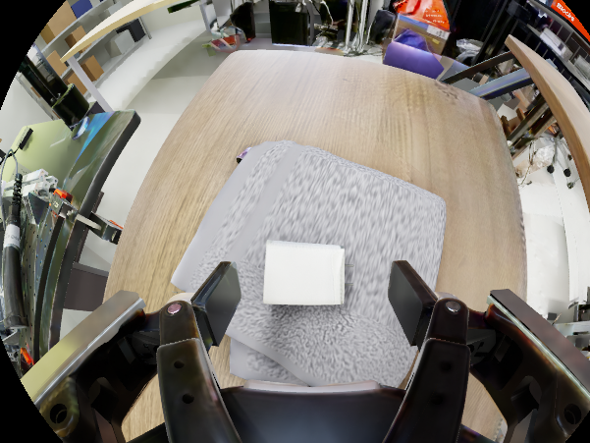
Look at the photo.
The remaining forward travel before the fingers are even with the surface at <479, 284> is two inches.
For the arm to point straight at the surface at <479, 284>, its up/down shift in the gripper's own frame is two inches down.
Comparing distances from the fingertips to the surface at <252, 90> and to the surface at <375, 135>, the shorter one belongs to the surface at <375, 135>.
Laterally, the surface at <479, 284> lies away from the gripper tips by six inches to the right.
